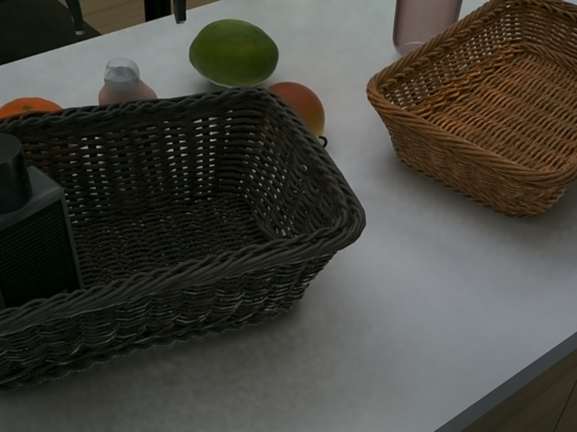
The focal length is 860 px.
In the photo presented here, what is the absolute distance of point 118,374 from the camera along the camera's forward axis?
1.880 feet

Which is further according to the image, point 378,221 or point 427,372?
point 378,221

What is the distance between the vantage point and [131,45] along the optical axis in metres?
0.905

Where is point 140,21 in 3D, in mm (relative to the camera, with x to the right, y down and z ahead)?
(-431, -566, 2494)

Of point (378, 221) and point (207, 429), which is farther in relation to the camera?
point (378, 221)

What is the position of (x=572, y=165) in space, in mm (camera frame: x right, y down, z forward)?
(220, -39, 664)

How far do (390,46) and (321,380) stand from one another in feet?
1.535

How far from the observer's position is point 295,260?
0.528 meters

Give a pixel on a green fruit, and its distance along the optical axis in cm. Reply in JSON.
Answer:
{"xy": [219, 41], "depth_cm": 80.2}

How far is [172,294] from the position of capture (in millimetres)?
525

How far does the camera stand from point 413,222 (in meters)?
0.707

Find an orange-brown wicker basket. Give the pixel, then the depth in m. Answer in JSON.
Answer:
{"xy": [452, 158], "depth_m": 0.703}

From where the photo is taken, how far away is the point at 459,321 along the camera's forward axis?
62.5 cm

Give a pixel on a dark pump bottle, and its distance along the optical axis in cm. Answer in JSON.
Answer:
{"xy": [3, 232], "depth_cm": 50.3}

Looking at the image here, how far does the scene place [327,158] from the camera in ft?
1.960

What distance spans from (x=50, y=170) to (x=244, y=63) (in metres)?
0.249

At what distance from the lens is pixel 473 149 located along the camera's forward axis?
2.200 ft

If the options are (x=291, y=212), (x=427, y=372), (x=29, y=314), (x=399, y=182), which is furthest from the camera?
(x=399, y=182)

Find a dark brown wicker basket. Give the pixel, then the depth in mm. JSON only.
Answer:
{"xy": [205, 300], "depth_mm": 545}

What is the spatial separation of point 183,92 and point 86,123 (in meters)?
0.229

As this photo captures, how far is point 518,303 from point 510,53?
0.342 m
